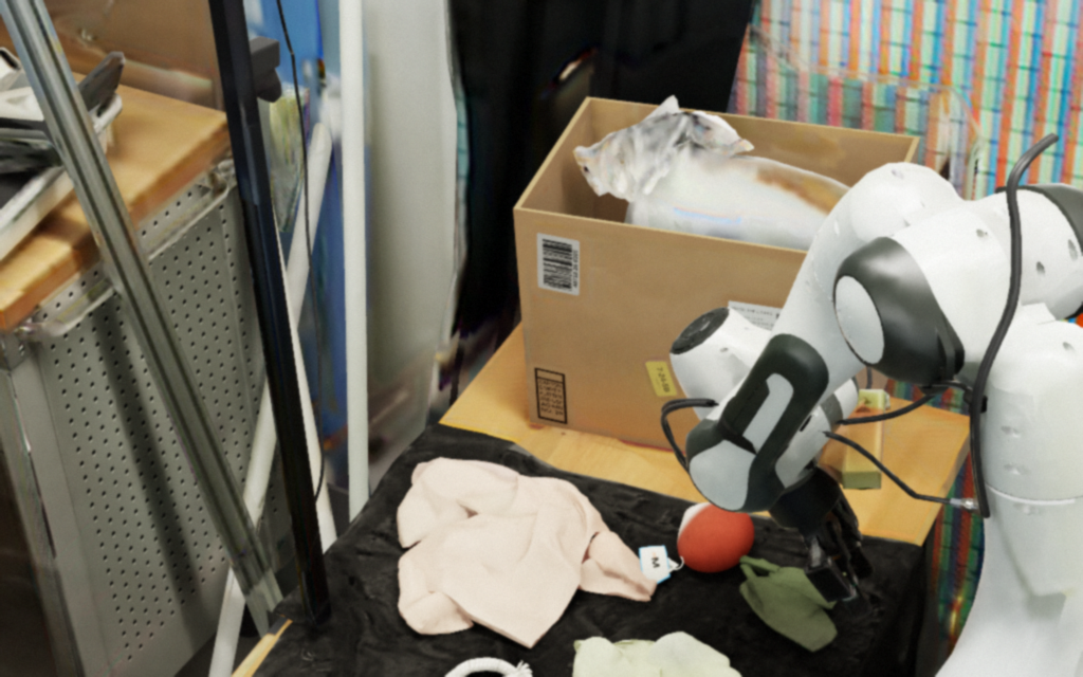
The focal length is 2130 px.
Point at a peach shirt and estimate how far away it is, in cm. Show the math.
Position in the image: (481, 512)
Endpoints: (398, 540), (642, 573)
Size in the image = sqrt((642 - 398)**2 + (573 - 540)**2) = 246 px
Physical size ~ 27.8 cm
Depth = focal length * physical size / size in the image = 2130 * 27.8 / 246 = 240.7 cm
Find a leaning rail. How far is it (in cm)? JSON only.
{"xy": [258, 582], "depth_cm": 305.7}
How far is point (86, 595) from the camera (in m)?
2.99
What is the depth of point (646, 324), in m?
2.40
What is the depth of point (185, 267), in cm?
301.0
